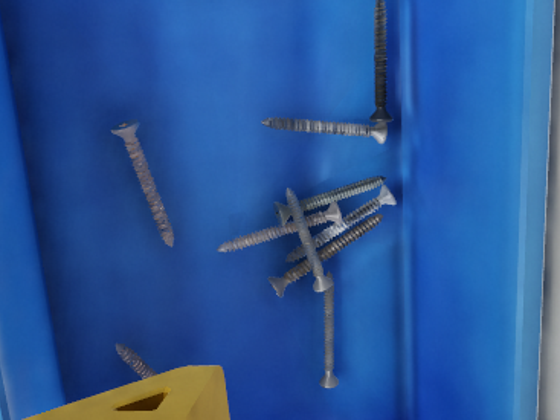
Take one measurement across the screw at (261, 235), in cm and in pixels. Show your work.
True size ≈ 1.9 cm
Edges: (216, 250), (295, 225)
Size in the image = sqrt((295 - 216)^2 + (250 - 225)^2) = 83 px
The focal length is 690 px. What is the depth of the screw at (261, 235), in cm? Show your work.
Depth = focal length * true size / size in the image = 690 * 1.9 / 83 = 15.8 cm
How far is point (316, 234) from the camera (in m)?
0.17
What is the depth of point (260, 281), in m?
0.17
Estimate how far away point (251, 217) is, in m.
0.16
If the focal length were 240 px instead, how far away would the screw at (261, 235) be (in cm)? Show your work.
Depth = focal length * true size / size in the image = 240 * 1.9 / 83 = 5.5 cm
